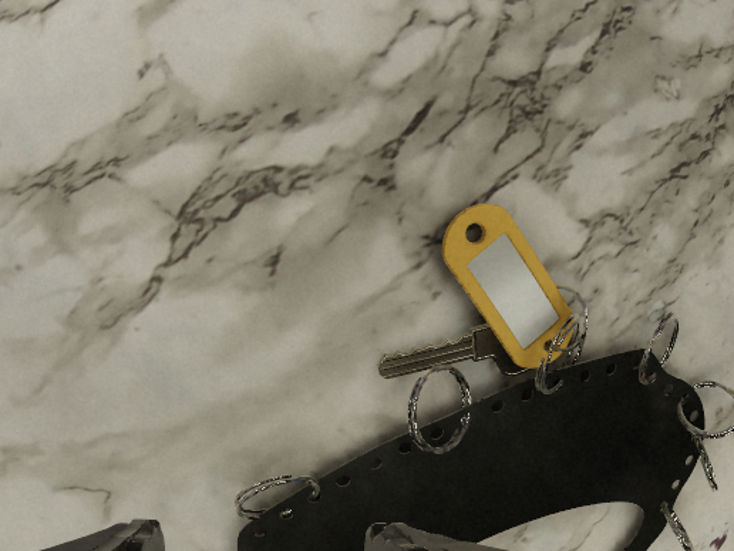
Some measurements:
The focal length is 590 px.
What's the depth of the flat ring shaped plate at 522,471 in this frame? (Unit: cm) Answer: about 16.9 centimeters
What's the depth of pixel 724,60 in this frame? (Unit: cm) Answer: about 16.5 centimeters
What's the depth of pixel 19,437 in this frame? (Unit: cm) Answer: about 14.2 centimeters
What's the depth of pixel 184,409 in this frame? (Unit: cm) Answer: about 15.0 centimeters
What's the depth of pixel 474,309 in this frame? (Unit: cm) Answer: about 16.1 centimeters
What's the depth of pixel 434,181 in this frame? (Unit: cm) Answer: about 15.2 centimeters
